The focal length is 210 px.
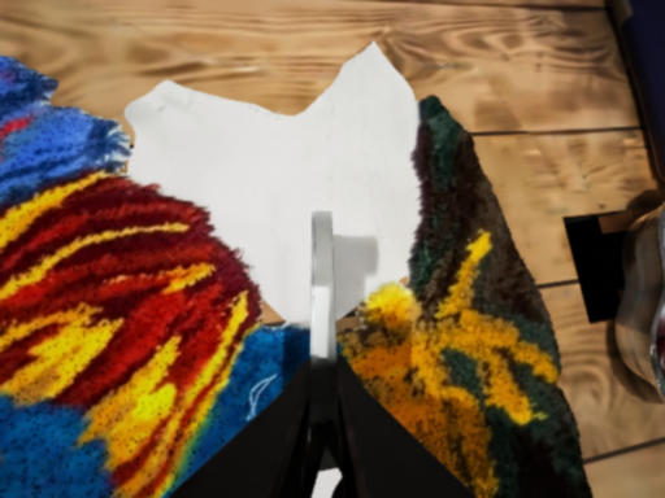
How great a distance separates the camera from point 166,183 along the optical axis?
0.184 m

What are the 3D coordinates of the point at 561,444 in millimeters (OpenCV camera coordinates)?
(211, 180, 195)

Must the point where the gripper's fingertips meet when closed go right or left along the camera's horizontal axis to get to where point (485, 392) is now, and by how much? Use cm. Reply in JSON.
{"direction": "right", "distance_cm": 14.3}

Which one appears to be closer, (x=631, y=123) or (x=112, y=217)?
(x=112, y=217)

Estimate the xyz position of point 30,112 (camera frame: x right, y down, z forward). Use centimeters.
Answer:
(-25.1, -11.4, 17.6)

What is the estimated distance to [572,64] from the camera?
25.7cm

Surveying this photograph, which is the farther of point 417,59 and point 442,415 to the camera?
point 417,59

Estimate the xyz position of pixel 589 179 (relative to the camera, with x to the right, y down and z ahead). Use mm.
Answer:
(290, -78, 239)

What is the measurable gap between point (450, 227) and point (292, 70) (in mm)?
222

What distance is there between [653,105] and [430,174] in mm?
291

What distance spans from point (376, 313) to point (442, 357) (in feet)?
0.241

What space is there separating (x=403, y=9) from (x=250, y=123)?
222mm

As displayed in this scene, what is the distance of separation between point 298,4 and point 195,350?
0.352 m

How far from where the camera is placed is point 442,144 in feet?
0.703

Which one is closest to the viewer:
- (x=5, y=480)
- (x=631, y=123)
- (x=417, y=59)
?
(x=5, y=480)

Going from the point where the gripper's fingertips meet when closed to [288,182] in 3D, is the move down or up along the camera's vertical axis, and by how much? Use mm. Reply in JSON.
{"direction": "up", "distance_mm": 120}

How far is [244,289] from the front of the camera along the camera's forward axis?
177mm

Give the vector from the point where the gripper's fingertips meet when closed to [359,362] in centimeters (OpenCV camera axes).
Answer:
(2.7, 4.0, 8.0)

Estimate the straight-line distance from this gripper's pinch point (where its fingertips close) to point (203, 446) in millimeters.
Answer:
143

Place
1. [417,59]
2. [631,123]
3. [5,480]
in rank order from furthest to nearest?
[631,123] → [417,59] → [5,480]

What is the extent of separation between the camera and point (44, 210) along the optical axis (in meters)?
0.165

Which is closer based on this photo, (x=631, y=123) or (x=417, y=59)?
(x=417, y=59)

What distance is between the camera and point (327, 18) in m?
0.225

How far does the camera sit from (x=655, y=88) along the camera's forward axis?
242 millimetres

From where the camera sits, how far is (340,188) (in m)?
0.199

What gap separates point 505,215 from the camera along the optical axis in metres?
0.221

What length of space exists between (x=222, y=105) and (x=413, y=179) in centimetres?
19.6
